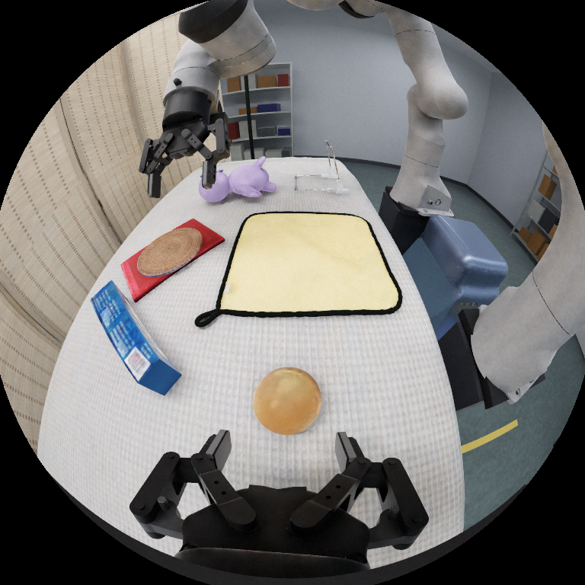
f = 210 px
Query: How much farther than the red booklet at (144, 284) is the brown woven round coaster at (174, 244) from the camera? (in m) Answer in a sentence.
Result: With the red booklet at (144, 284) set to zero depth, the brown woven round coaster at (174, 244) sits at 0.066 meters.
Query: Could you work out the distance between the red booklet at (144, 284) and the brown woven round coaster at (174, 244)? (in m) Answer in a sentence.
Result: The 3D distance between the red booklet at (144, 284) and the brown woven round coaster at (174, 244) comes to 0.113 meters.
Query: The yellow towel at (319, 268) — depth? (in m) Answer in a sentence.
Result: The yellow towel at (319, 268) lies at roughly 0.341 meters from the camera.
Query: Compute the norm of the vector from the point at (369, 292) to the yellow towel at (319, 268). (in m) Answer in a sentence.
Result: The direct distance between the point at (369, 292) and the yellow towel at (319, 268) works out to 0.091 meters.
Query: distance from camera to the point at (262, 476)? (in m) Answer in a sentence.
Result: The estimated depth of the point at (262, 476) from the camera is 0.158 meters.
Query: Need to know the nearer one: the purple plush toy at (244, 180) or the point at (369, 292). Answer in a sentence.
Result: Looking at the purple plush toy at (244, 180) and the point at (369, 292), what sits nearer the lens is the point at (369, 292).
